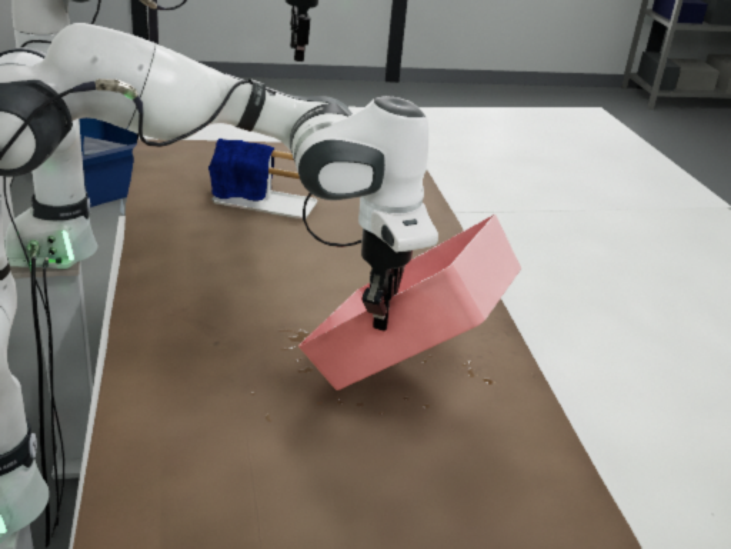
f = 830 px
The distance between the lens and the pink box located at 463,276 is 1.2 metres.
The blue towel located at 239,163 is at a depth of 2.0 metres.
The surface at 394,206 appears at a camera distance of 1.1 metres.
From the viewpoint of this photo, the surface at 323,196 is 1.1 metres away.
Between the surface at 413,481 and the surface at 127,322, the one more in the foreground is the surface at 413,481.
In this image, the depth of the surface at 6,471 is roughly 1.2 metres.
